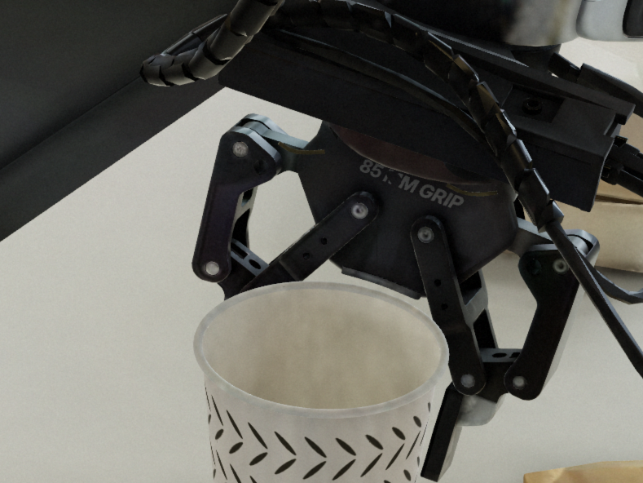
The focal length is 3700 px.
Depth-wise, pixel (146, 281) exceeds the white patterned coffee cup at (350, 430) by 0.29 meters.
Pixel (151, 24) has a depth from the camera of 2.34 meters.
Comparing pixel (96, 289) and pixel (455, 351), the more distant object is pixel (96, 289).
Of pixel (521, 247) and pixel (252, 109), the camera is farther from pixel (252, 109).
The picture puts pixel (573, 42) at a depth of 1.59 meters.
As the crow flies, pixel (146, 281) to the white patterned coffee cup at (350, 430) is 0.30 meters.
